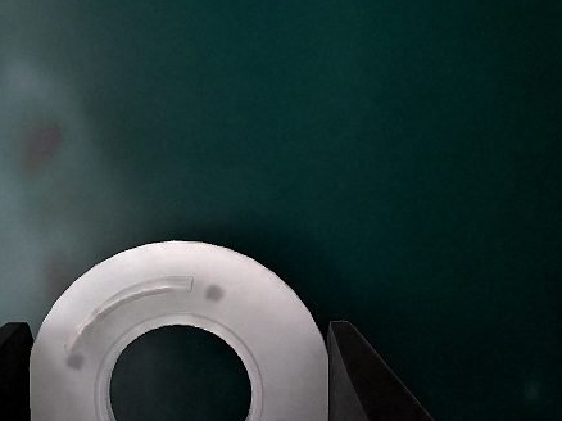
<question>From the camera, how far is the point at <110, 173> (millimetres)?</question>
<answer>105 millimetres from the camera.</answer>
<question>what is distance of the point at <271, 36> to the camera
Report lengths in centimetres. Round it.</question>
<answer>10 centimetres, roughly.</answer>
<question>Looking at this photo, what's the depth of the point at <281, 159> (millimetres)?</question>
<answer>Close to 106 millimetres.</answer>
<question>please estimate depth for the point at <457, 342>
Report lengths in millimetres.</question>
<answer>Roughly 110 millimetres from the viewpoint.</answer>
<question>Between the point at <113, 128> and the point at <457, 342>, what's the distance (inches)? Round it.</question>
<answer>Roughly 3 inches.</answer>
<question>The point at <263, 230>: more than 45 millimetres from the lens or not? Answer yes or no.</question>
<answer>Yes.</answer>
